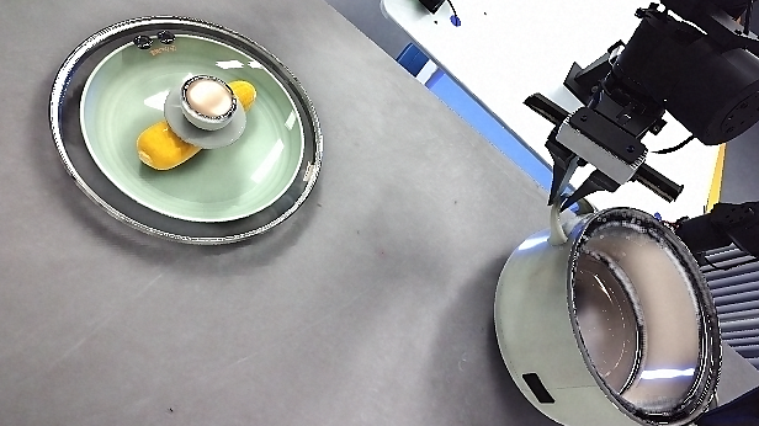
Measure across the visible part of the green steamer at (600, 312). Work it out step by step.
Actual size ≈ 27.0 cm
Endpoints: (494, 308), (718, 318)
Apparent size = √((718 - 494)² + (318 - 308)²) = 224 px
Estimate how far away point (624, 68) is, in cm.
38.2
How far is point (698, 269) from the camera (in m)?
0.559
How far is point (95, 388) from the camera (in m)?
0.375
